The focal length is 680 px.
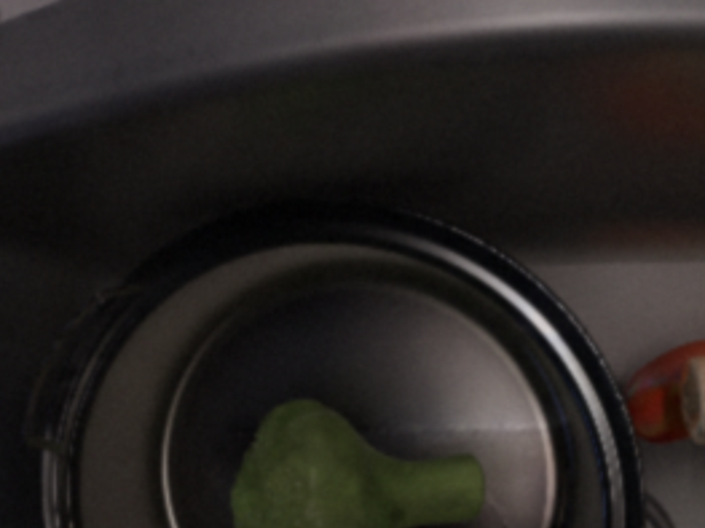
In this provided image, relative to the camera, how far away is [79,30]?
0.067 metres

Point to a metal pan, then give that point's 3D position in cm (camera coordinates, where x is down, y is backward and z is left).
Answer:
(170, 438), at (3.6, -13.3, 3.7)

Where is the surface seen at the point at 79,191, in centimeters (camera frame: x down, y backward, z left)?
(-1.1, -9.1, 3.8)

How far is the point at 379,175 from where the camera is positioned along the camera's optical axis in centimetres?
9.4

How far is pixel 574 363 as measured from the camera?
0.091m

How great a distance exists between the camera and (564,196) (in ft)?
0.343

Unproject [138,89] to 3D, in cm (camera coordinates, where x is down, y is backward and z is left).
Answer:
(-1.8, -6.5, 2.1)

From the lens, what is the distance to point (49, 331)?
0.128m

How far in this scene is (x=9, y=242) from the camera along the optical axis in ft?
0.367

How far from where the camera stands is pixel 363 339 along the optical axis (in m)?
0.126

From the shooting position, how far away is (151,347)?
11.8 centimetres

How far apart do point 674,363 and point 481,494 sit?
39 millimetres

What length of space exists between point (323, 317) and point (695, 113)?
0.078 metres

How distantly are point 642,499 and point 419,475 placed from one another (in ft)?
0.124
